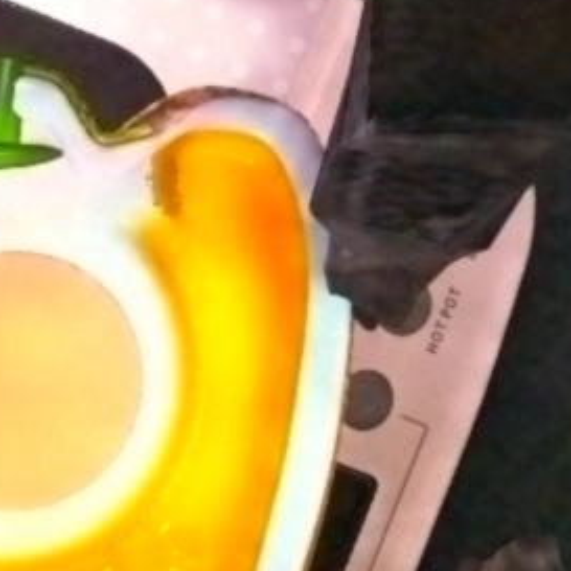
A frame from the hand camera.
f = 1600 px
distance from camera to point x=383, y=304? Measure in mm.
113 mm.

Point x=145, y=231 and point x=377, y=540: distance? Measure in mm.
129 mm.

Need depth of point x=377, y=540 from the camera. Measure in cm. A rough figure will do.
23 cm.

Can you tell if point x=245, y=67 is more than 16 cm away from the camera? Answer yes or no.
Yes.

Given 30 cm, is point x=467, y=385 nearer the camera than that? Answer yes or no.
Yes.

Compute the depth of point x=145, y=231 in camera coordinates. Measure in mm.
114 mm.

